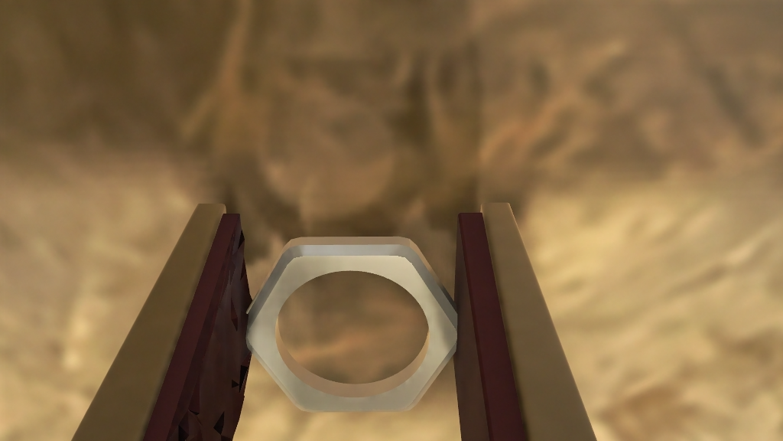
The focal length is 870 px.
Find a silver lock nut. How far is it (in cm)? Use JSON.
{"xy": [264, 309], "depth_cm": 10.8}
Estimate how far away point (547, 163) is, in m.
0.122
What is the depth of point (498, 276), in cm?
9.4
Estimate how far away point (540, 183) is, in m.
0.123
